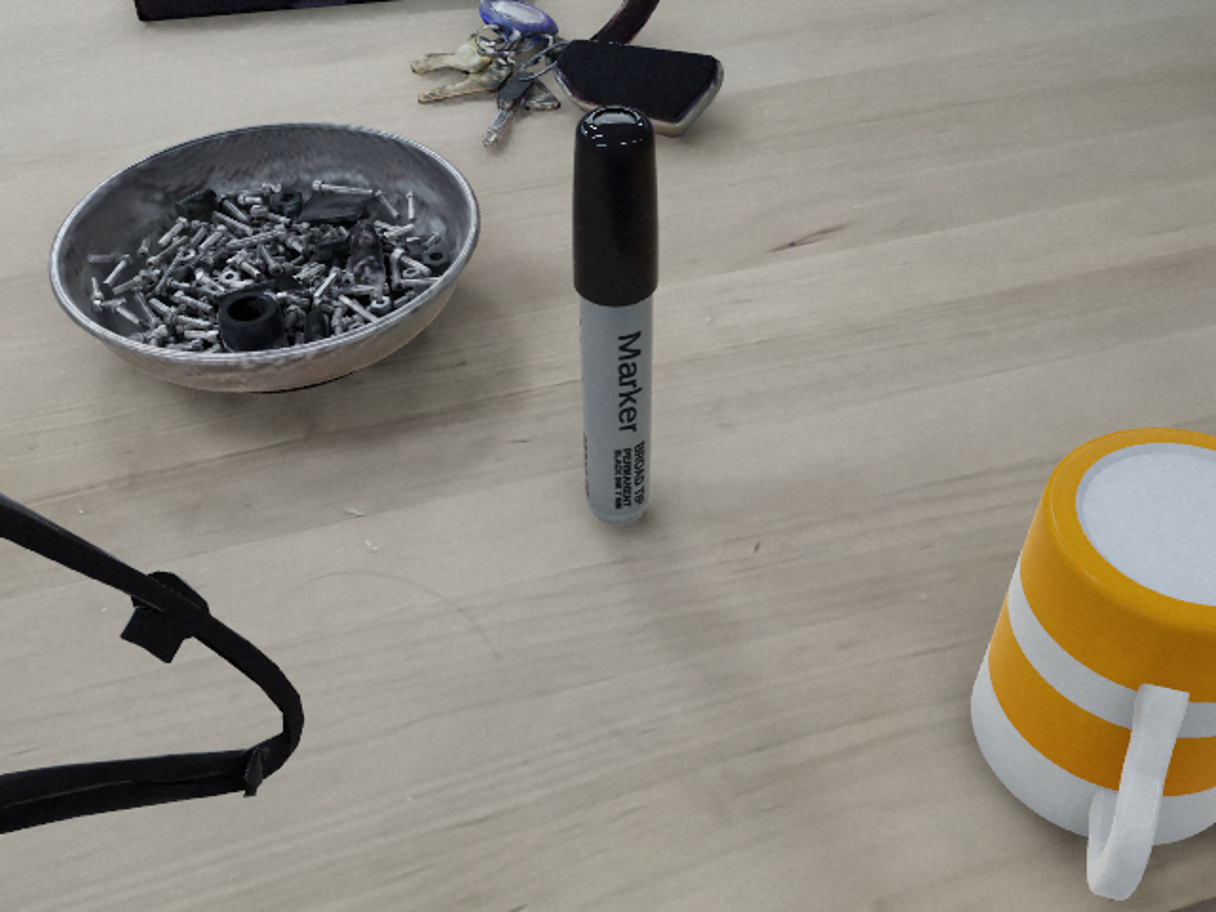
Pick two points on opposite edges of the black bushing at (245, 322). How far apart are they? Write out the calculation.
Actual size: about 2.1 cm
Endpoints: (218, 327), (282, 317)
Size in the image = sqrt((282 - 218)^2 + (327 - 317)^2) = 65 px
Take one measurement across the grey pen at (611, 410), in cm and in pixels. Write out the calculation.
Actual size: about 2.1 cm
Endpoints: (581, 410), (651, 410)
Size in the image = 651 - 581 = 70 px
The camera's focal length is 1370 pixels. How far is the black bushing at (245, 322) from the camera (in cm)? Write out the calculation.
Distance = focal length * actual size / size in the image = 1370 * 2.1 / 65 = 44.3 cm
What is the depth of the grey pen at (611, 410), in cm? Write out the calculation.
Distance = focal length * actual size / size in the image = 1370 * 2.1 / 70 = 41.1 cm
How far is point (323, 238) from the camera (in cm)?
49.4
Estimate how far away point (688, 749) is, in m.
0.371
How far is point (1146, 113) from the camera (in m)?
0.606
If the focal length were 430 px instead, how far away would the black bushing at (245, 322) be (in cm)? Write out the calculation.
Distance = focal length * actual size / size in the image = 430 * 2.1 / 65 = 13.9 cm
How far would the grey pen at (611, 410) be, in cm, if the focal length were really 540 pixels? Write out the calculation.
Distance = focal length * actual size / size in the image = 540 * 2.1 / 70 = 16.2 cm
